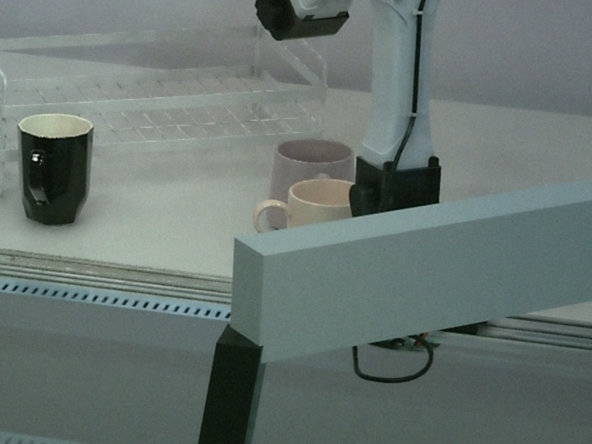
Quick one: is the black cup located at [66, 152] under 0.1 ft wide? Write 1 for yes and 0 for no. -> 0
Compute the depth of the black cup located at [66, 152] in camera coordinates. [feet] No need to be exact. -> 11
